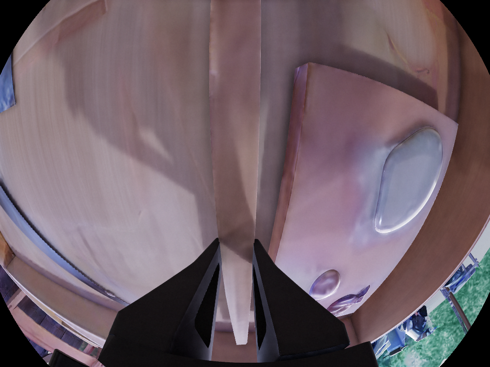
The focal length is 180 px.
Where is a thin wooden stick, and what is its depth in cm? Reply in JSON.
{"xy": [240, 56], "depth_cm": 5.8}
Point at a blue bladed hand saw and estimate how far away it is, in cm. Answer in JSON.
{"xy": [55, 256], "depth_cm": 16.8}
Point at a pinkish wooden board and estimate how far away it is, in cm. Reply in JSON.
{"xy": [333, 203], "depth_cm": 10.0}
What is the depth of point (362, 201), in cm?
10.0
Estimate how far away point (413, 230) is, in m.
0.12
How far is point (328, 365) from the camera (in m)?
0.02
